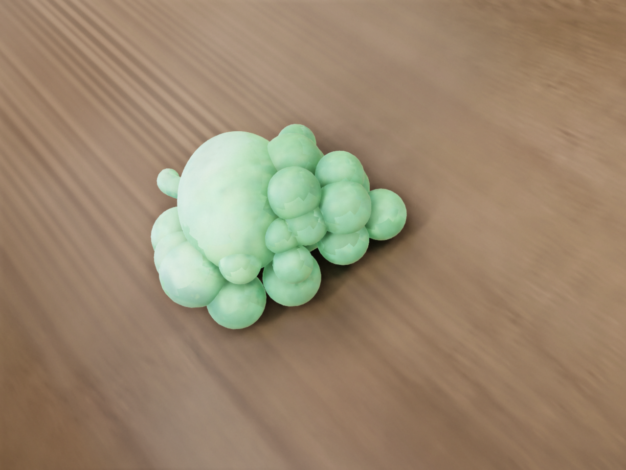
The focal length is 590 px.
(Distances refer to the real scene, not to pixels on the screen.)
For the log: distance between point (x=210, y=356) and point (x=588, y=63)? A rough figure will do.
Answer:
about 15 centimeters
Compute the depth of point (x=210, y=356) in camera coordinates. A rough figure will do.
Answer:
about 19 centimeters
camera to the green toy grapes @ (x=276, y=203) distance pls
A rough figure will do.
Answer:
about 16 centimeters
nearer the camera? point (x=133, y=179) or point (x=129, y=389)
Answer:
point (x=129, y=389)
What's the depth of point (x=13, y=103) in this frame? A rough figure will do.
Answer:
about 26 centimeters
